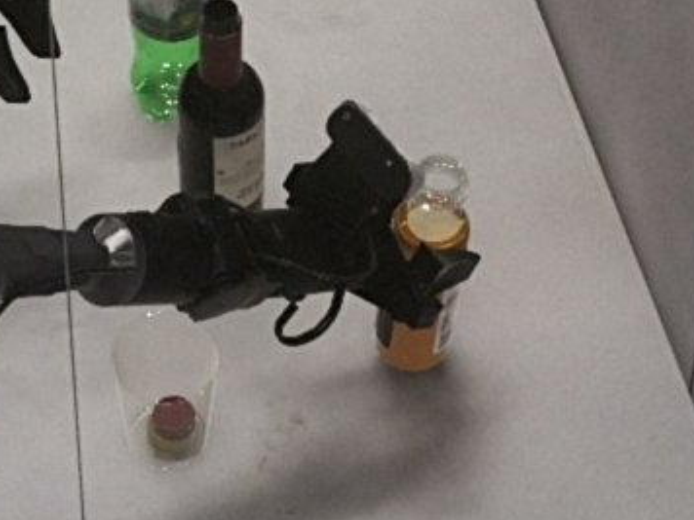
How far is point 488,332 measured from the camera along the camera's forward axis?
2.452 meters

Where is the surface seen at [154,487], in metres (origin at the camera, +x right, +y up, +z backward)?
(-0.130, -0.155, -2.368)

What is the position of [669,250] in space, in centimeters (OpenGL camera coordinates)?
(22.2, 0.7, -240.2)

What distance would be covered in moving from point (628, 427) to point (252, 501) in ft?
0.873

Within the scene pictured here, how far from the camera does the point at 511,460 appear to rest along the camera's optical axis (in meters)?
2.389

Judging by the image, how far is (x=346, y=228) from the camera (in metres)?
2.214

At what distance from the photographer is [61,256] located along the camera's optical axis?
2044 millimetres

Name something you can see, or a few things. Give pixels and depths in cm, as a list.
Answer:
- transparent cup [156,429]: 232.8 cm
- wine bottle [223,84]: 235.4 cm

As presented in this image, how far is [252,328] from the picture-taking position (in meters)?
2.449

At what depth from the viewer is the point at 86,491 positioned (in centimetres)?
236.5

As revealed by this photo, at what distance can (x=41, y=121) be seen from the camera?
8.377ft

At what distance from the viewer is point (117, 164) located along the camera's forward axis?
8.306 ft
